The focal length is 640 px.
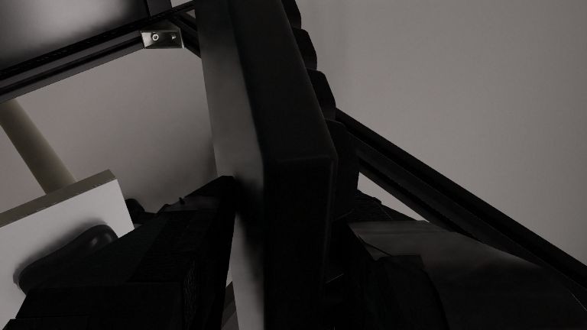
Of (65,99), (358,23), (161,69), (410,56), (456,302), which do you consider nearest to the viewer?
(456,302)

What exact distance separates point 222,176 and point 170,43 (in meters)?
0.444

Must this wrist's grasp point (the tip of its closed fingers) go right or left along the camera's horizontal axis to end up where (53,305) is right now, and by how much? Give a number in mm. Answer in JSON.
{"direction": "left", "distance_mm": 31}

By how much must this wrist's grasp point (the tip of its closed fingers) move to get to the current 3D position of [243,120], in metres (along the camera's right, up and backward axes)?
(-0.004, 0.016, 0.046)

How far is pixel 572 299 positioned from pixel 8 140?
140.5cm

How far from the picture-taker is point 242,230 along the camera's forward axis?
0.160 metres

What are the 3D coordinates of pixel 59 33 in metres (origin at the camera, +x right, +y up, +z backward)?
(-0.206, 0.116, -0.560)

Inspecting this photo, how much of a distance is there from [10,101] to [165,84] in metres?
0.631

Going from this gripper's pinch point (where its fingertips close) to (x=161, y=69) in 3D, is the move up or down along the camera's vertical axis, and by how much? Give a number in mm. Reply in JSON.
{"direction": "up", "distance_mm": 230}

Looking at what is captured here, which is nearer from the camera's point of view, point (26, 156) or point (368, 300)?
point (368, 300)

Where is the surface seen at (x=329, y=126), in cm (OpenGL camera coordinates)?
(0.7, 0.8, -12.4)

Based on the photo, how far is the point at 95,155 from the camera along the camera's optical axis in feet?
4.862

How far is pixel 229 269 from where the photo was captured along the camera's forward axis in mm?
1936

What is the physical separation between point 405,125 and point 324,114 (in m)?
2.030

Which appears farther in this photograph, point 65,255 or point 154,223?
point 65,255

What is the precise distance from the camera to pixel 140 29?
57.9 cm

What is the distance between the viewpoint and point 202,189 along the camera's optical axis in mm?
156

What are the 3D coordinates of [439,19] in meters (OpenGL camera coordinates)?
(0.454, 0.454, -1.979)

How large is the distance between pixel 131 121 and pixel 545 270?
146.4 cm

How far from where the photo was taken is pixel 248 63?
11.8 cm

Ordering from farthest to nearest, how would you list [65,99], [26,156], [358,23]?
[358,23]
[65,99]
[26,156]

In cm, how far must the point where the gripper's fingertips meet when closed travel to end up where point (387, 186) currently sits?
23.0

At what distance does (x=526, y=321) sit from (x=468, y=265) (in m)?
0.014

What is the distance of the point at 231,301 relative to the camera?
1306 mm

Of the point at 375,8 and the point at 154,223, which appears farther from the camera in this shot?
the point at 375,8

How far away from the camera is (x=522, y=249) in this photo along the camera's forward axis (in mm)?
321

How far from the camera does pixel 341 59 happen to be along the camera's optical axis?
181.0 cm
